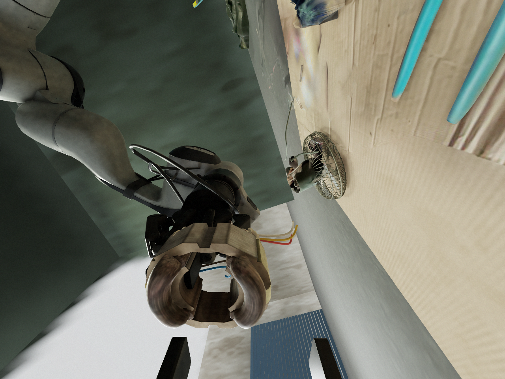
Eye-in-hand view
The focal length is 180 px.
Hey, is the wound stator at column 250, row 309 within 6 centimetres of your fingertips right now? (yes/no)
=> Yes
which way to nudge the arm for the teal handled pliers at column 464, row 101, left or right
=> Right
What would it take, sideways and vertically, for the arm to point at the surface at column 441, row 109?
=> Right by 21.5 centimetres, up by 12.5 centimetres
The surface at column 148, row 148: lateral and vertical shift needed to align the TCP?
=> Left by 11.6 centimetres, up by 8.3 centimetres
How far do I shift left or right to line up with the surface at column 462, row 289?
=> Right by 30.2 centimetres
